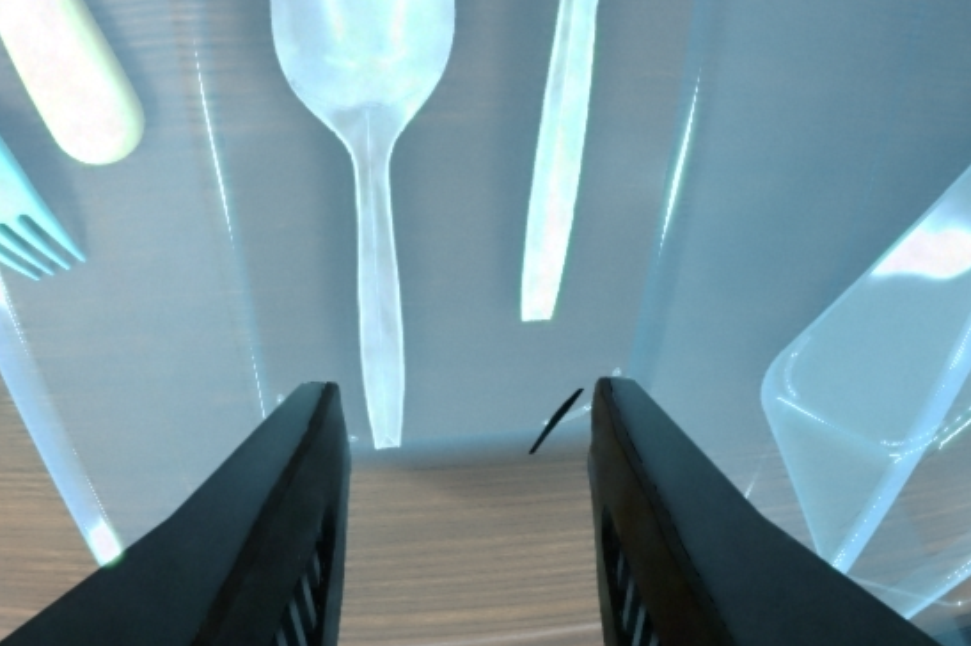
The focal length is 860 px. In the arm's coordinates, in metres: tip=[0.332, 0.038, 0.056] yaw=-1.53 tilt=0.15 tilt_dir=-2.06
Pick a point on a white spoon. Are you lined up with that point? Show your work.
White spoon: at (391, 34)
Going straight down, the gripper lands at: (409, 83)
Error right in the picture ≈ -0.003 m
Error up in the picture ≈ 0.012 m
Picture right, in the arm's axes = (cos(yaw), sin(yaw)) = (cos(-1.53), sin(-1.53)) = (0.041, -0.999)
Picture up, in the arm's axes = (-sin(yaw), cos(yaw)) = (0.999, 0.041)
Move = error right · picture right + error up · picture up = -0.003 · (0.041, -0.999) + 0.012 · (0.999, 0.041) = (0.012, 0.003) m
Goal = tip + move = (0.332, 0.038) + (0.012, 0.003) = (0.344, 0.041) m
Distance to move = √(0.012² + 0.003²) = 0.012 m
Lined up (within 0.02 m)? 0.012 < 0.02, so yes
